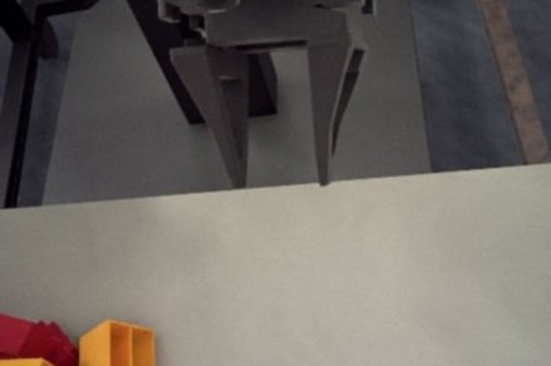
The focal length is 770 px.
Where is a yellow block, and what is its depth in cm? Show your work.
Pixel: (131, 350)
Edge pixels: (79, 356), (154, 356)
Size in the image = 154 - 79 = 75 px
Real size ≈ 4.3 cm
Depth = focal length × real size / size in the image = 770 × 4.3 / 75 = 44.1 cm
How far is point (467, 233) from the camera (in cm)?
46.7
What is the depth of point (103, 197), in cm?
119.0
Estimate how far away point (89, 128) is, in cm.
127.0
